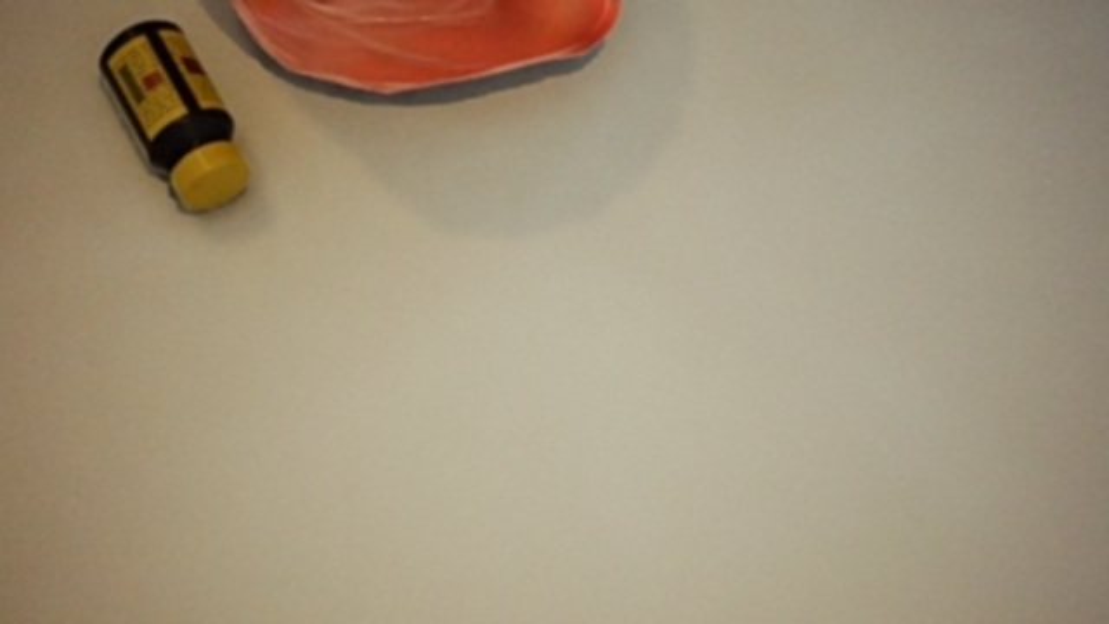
object width the black bottle located at (177, 84) (cm):
5.1
the black bottle located at (177, 84) depth estimate (cm):
98.2
